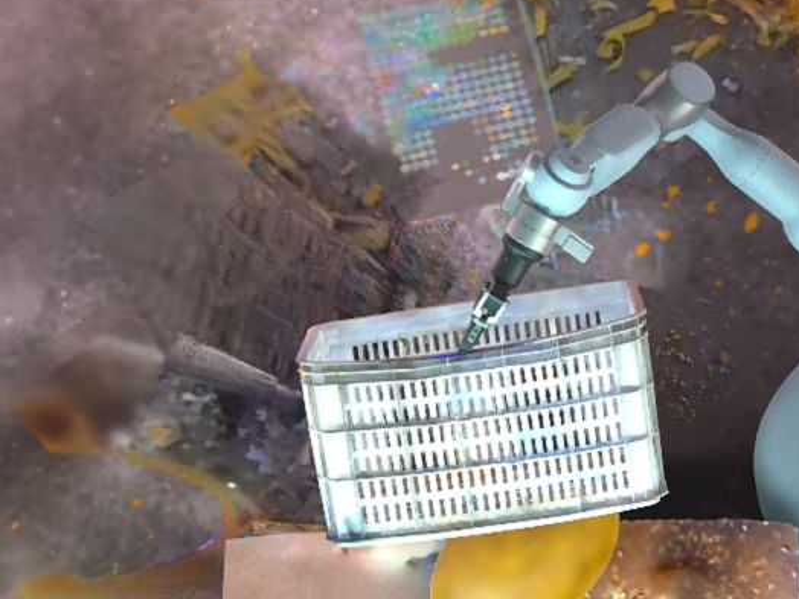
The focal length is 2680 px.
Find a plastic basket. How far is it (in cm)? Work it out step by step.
Pixel: (630, 453)
Edges: (311, 440), (653, 391)
Span in pixels = √((653 - 311)² + (440 - 391)²) = 345 px
Actual span ≈ 51.5 cm
Distance from the camera = focal length × actual span / span in pixels = 2680 × 51.5 / 345 = 400.1 cm
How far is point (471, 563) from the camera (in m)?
4.37
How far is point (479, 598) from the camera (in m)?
4.36
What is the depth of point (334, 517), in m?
4.01
